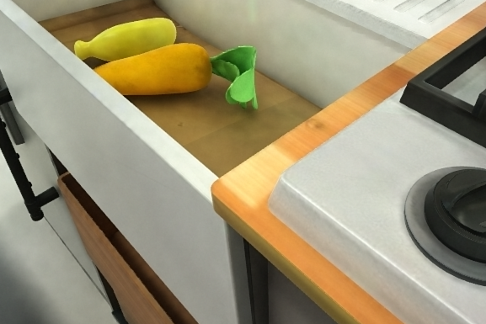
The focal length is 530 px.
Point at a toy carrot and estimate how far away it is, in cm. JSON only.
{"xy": [171, 65], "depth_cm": 38.9}
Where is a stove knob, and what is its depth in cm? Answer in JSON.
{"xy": [461, 204], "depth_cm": 17.0}
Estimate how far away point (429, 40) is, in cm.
29.9
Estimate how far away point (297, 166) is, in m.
0.209
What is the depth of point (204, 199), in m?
0.236
